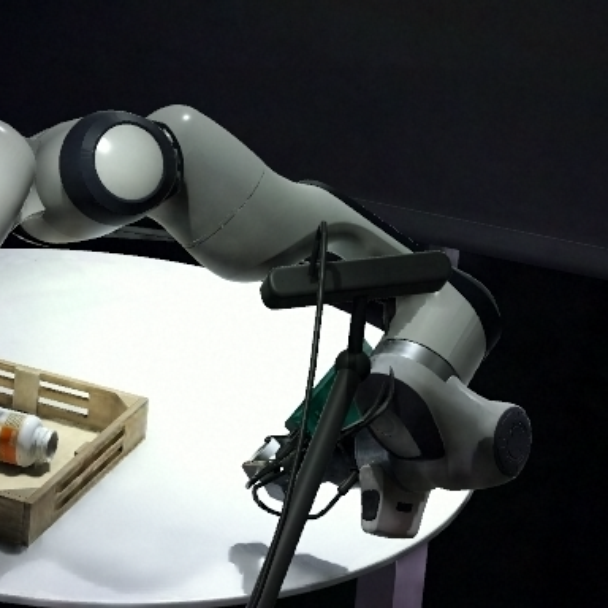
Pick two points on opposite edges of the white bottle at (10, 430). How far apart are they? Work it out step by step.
Actual size: about 5.6 cm
Opposite edges: (3, 462), (16, 411)
Apparent size = sqrt((16 - 3)^2 + (462 - 411)^2) = 53 px
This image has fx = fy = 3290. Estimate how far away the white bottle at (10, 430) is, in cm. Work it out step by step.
Depth = focal length * actual size / apparent size = 3290 * 5.6 / 53 = 347.6 cm
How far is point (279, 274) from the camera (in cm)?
290.7
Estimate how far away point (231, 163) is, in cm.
306.0
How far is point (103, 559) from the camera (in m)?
3.38
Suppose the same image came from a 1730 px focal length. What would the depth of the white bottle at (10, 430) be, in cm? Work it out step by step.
Depth = focal length * actual size / apparent size = 1730 * 5.6 / 53 = 182.8 cm
